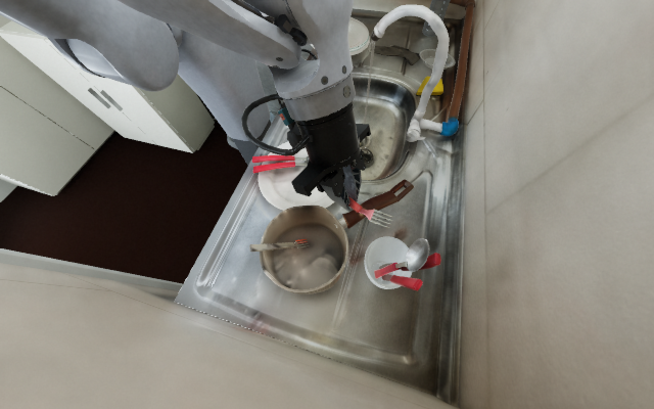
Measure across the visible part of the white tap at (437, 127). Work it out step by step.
True size ≈ 12.5 cm
Opposite edges: (410, 120), (454, 132)
Size in the image = sqrt((454 - 410)^2 + (132 - 120)^2) = 46 px
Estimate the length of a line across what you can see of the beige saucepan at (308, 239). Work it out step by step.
True size ≈ 19.1 cm
Opposite edges: (287, 290), (322, 206)
Size in the image = sqrt((322 - 287)^2 + (290 - 206)^2) = 91 px
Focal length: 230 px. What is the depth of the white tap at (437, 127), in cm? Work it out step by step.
Depth = focal length * true size / size in the image = 230 * 12.5 / 46 = 62.5 cm
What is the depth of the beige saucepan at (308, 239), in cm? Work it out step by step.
Depth = focal length * true size / size in the image = 230 * 19.1 / 91 = 48.3 cm
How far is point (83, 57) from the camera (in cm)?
32.8
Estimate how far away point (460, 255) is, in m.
0.46
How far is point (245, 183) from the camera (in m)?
0.59
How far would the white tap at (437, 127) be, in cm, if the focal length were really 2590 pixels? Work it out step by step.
Depth = focal length * true size / size in the image = 2590 * 12.5 / 46 = 703.8 cm
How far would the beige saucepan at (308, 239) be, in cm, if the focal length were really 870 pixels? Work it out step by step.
Depth = focal length * true size / size in the image = 870 * 19.1 / 91 = 182.6 cm
